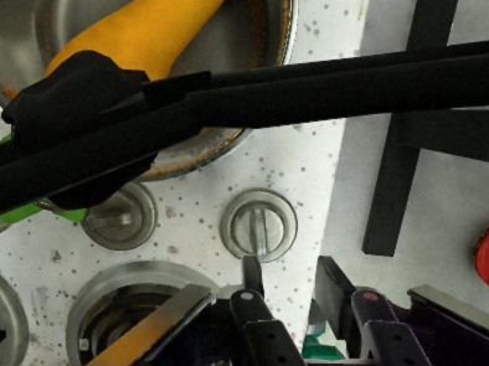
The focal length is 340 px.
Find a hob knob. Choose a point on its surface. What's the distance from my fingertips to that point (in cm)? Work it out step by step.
Where the fingertips would meet: at (286, 272), depth ≈ 16.9 cm
Hob knob: at (255, 226), depth ≈ 21.3 cm
Ahead = object depth - fingertip depth = 21.3 - 16.9 = 4.4 cm
Right of the fingertips ≈ -1.2 cm
Down from the fingertips ≈ -2.0 cm
Total distance = sqrt(ahead^2 + right^2 + down^2) = sqrt(4.4^2 + (-1.2)^2 + (-2.0)^2) = 5.0 cm
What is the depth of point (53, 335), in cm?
26.1
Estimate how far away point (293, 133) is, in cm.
21.6
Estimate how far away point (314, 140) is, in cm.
21.8
